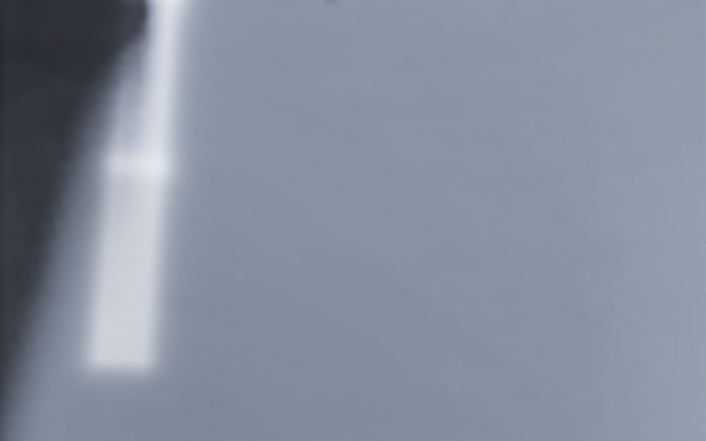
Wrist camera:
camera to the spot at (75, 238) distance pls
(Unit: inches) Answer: 3.1 inches
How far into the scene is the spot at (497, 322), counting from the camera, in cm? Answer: 7.6 centimeters
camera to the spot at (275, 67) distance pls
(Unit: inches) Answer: 3.2 inches
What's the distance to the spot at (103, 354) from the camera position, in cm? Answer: 7.7 centimeters
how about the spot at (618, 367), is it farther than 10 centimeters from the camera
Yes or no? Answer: no
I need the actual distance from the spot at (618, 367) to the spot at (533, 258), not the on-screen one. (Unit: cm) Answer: 1.3 centimeters
